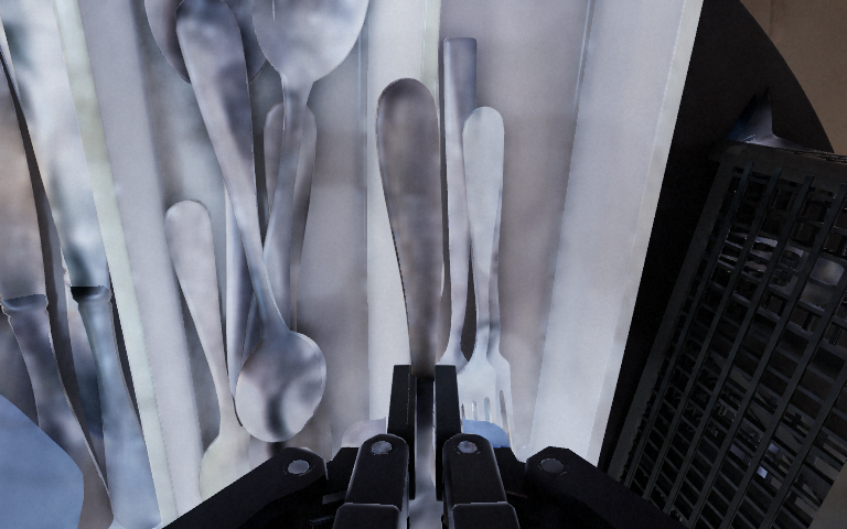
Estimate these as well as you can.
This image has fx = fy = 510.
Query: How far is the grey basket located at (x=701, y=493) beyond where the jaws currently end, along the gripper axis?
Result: ~5.6 centimeters
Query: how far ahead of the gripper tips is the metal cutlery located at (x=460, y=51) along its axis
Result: ~6.5 centimeters
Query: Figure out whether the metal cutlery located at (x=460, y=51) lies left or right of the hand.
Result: right
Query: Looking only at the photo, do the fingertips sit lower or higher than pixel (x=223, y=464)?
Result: higher
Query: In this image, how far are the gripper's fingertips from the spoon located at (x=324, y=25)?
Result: ~12.9 centimeters
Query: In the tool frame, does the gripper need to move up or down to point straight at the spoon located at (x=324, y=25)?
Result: up
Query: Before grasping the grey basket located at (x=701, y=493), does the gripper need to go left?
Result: no
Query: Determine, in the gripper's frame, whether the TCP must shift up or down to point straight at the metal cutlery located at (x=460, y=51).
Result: up
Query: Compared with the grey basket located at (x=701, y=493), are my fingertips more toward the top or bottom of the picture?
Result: top
